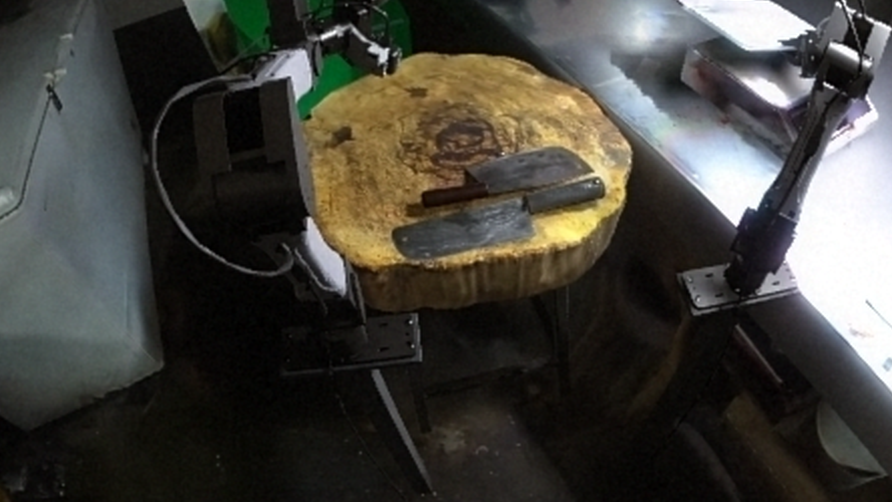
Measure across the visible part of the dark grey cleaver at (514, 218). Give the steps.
Actual size ≈ 36.3 cm
Edges: (398, 248), (604, 196)
Size in the image = √((604 - 398)² + (248 - 196)²) = 212 px
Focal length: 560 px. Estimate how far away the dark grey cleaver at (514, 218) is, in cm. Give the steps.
Distance from the camera = focal length · actual size / size in the image = 560 · 36.3 / 212 = 95.9 cm
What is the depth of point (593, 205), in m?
0.981
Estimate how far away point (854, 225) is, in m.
0.957
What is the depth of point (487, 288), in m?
0.957
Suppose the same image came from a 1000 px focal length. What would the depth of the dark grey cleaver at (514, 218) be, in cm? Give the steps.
Distance from the camera = focal length · actual size / size in the image = 1000 · 36.3 / 212 = 171.2 cm
